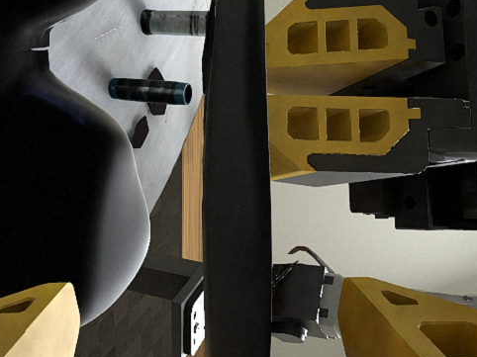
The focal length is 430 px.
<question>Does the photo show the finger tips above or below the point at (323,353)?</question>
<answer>In the photo, the finger tips are above the point at (323,353).</answer>
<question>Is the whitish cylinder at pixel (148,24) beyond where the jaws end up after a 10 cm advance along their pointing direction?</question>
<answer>Yes</answer>
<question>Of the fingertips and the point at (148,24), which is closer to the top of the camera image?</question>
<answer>The point at (148,24) is nearer the top of the camera image than the fingertips.</answer>
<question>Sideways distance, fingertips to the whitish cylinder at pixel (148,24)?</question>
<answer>Something like 0.042 m to the left.</answer>
